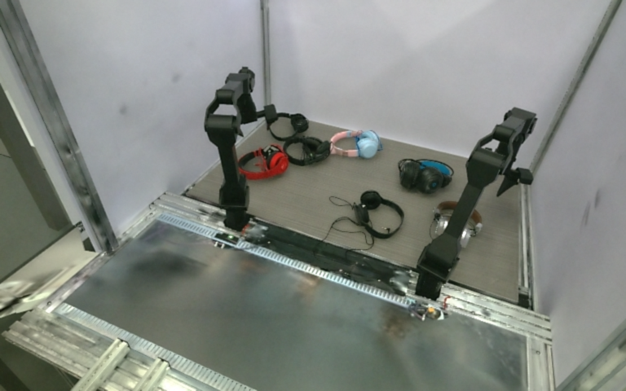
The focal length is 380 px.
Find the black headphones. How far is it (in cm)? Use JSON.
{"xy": [371, 199], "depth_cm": 126.6}
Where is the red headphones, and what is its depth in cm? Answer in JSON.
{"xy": [275, 167], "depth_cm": 138.1}
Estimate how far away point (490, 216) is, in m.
1.311
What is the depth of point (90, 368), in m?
0.814
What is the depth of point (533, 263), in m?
1.193
